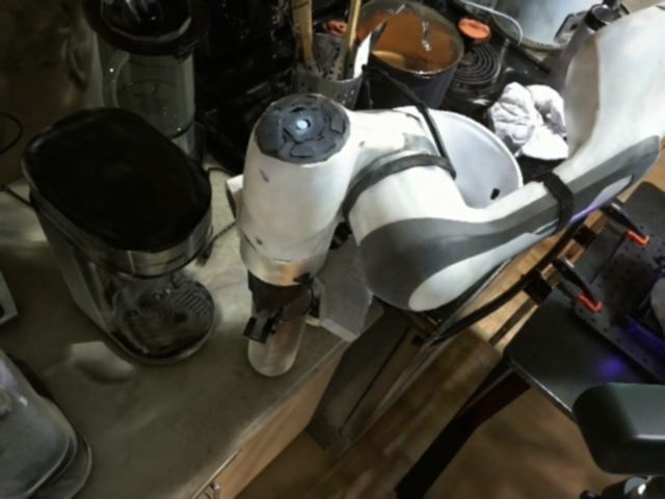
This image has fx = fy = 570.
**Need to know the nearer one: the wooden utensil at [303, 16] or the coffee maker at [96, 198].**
I'd say the coffee maker.

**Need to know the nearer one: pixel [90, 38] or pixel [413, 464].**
I'd say pixel [90, 38].

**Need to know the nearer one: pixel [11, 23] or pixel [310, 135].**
I'd say pixel [310, 135].

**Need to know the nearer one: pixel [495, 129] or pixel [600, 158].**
I'd say pixel [600, 158].

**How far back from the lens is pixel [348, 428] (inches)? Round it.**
It's about 56 inches away.

